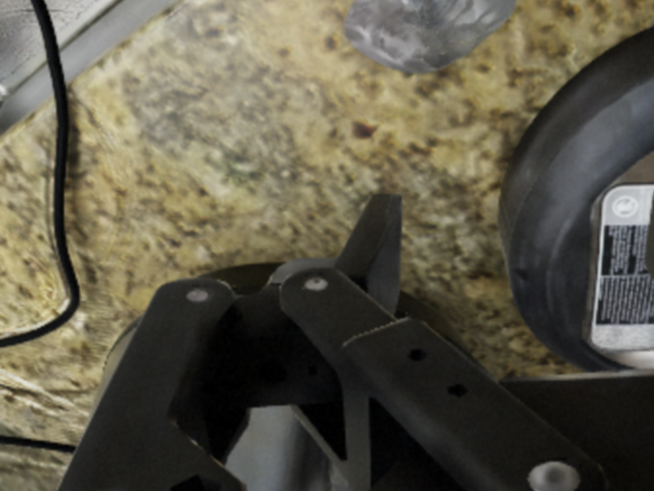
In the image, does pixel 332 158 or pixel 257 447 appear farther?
pixel 332 158

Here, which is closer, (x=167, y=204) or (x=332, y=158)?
(x=332, y=158)

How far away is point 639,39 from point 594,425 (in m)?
0.235

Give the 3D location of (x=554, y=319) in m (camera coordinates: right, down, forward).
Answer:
(0.109, 0.037, 0.342)

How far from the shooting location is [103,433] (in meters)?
0.091

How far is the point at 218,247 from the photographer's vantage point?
39.6 cm

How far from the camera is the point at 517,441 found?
7.8cm

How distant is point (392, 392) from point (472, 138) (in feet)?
0.840

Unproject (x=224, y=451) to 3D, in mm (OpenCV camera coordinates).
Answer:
(-17, 34, 118)

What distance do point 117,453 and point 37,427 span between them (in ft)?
1.772

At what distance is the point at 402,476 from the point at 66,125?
304mm

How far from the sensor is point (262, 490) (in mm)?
277

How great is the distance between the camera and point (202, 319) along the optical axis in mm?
113

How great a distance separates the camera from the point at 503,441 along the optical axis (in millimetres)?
78

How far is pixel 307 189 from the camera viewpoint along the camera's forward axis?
0.361 metres

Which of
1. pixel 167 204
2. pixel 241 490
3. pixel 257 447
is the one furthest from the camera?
pixel 167 204

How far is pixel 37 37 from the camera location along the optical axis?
487 mm

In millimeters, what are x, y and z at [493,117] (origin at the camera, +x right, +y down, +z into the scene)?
(75, -57, 321)

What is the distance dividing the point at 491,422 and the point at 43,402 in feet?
1.721

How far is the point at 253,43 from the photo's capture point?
308mm

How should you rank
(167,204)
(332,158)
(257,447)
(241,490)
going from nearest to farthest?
(241,490)
(257,447)
(332,158)
(167,204)

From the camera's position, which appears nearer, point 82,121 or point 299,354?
point 299,354

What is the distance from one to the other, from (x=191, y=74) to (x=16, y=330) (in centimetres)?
25.6
